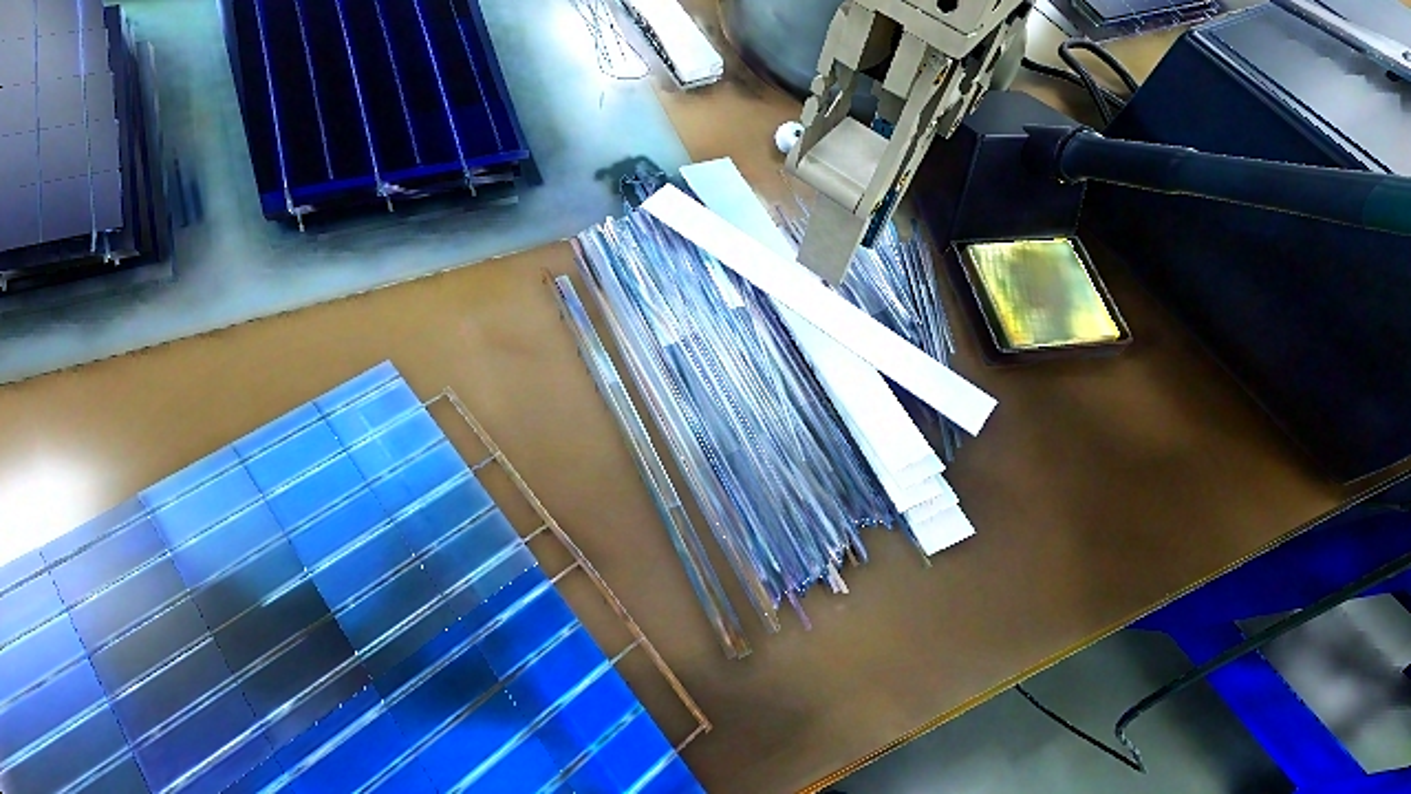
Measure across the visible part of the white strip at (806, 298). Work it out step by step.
True size ≈ 18.4 cm
Edges: (652, 196), (985, 418)
Apparent size = sqrt((985 - 652)^2 + (418 - 196)^2) = 400 px
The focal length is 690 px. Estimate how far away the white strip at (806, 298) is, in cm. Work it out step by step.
Distance = focal length * true size / apparent size = 690 * 18.4 / 400 = 31.7 cm
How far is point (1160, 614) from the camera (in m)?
0.962
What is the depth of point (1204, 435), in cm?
32.1
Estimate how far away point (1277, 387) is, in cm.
31.9
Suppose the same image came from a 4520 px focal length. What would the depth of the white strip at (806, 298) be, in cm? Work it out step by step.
Distance = focal length * true size / apparent size = 4520 * 18.4 / 400 = 207.9 cm
